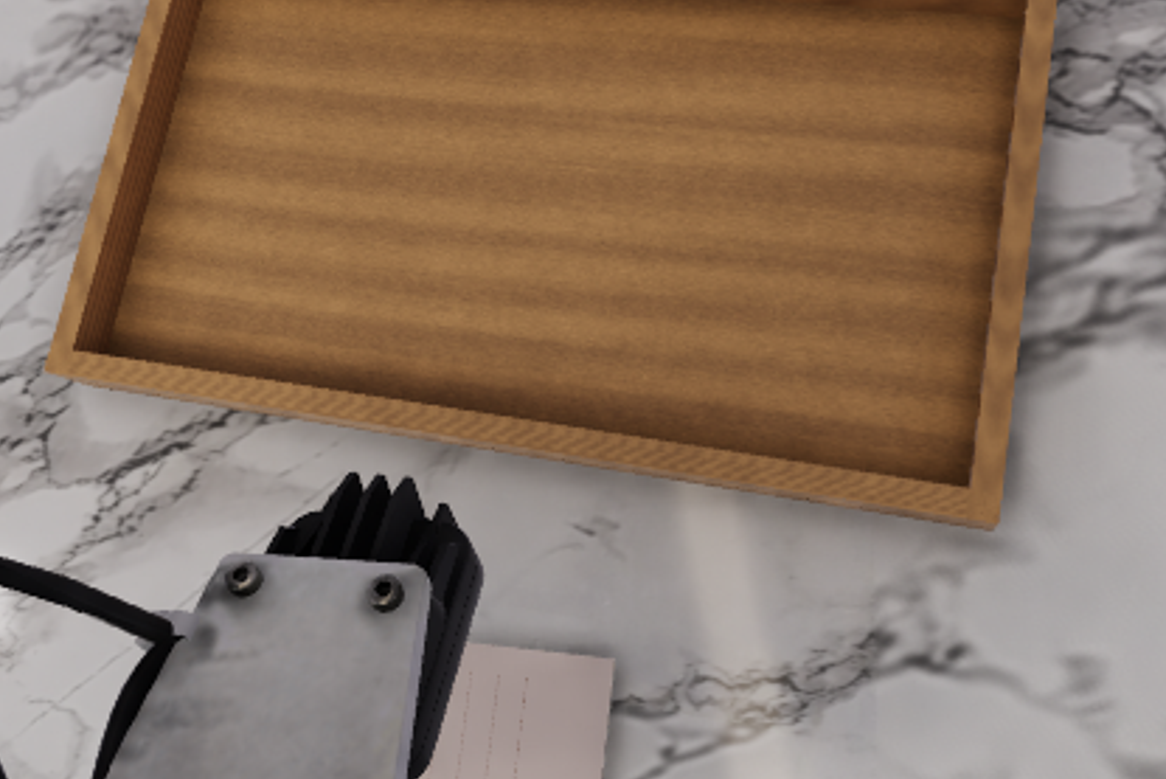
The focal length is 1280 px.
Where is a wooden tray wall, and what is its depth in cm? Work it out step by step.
Location: (476, 434)
Edges: (64, 367), (968, 506)
Size in pixels = sqrt((968 - 64)**2 + (506 - 367)**2) = 915 px
Physical size ~ 27.4 cm
Distance from the camera = focal length * physical size / size in pixels = 1280 * 27.4 / 915 = 38.3 cm
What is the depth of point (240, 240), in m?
0.418
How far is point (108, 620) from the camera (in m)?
0.200
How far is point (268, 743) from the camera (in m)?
0.189
